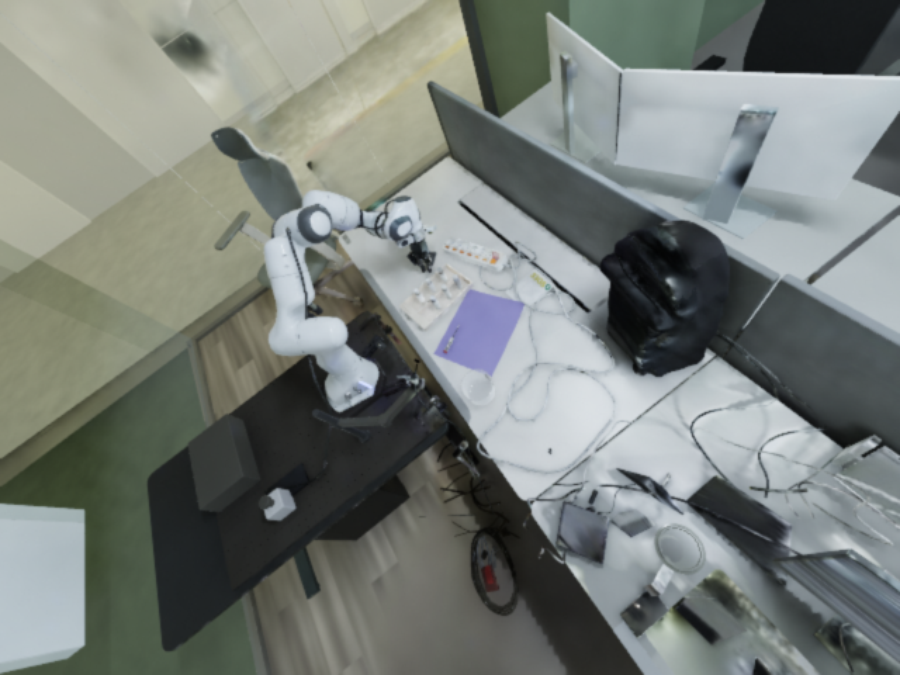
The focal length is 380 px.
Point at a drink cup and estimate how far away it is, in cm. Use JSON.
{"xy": [686, 561], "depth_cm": 85.0}
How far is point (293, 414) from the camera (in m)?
1.506
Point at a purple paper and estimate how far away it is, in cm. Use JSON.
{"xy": [494, 319], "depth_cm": 146.3}
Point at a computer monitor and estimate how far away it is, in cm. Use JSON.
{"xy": [862, 591], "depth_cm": 60.5}
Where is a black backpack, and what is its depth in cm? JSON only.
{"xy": [661, 279], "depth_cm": 89.4}
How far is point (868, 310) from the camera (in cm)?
109.0
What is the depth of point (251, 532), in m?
1.317
